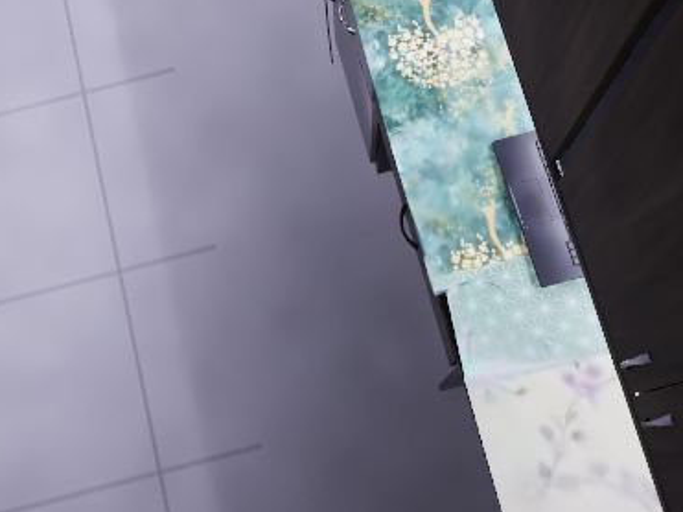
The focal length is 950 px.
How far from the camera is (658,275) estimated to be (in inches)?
47.01

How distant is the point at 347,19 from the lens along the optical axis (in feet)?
7.967

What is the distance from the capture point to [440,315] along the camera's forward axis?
2.131 meters

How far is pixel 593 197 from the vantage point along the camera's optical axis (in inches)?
53.48

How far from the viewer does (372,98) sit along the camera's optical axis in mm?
2332

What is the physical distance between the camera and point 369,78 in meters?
2.288

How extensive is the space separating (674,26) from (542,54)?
18.22 inches

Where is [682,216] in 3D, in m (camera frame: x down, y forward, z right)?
(-0.045, 1.070, 0.376)

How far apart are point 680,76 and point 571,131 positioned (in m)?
0.413

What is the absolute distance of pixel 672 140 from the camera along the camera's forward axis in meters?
1.036

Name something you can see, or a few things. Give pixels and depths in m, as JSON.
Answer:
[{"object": "cabinet door", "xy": [648, 400], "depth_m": 1.367}]

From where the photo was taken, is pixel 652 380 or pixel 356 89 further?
pixel 356 89

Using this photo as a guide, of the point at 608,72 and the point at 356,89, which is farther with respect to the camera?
the point at 356,89

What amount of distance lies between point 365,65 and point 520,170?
1.553 ft

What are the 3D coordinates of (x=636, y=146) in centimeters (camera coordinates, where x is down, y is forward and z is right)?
(-13.2, 114.6, 35.0)

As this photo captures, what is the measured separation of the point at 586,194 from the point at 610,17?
13.25 inches

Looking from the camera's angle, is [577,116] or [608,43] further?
[577,116]

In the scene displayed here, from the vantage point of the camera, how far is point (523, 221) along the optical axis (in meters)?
2.073
